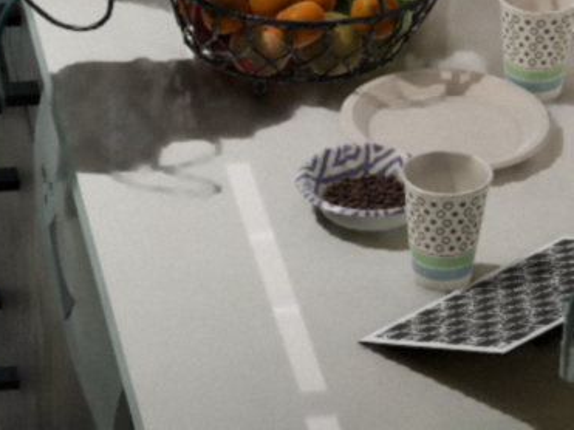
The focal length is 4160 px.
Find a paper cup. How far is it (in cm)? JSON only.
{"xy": [452, 204], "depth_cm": 406.9}
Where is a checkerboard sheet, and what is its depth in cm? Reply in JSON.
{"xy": [502, 307], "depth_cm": 403.2}
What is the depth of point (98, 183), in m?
4.32
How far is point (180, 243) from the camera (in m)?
4.22
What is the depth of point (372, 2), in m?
4.45
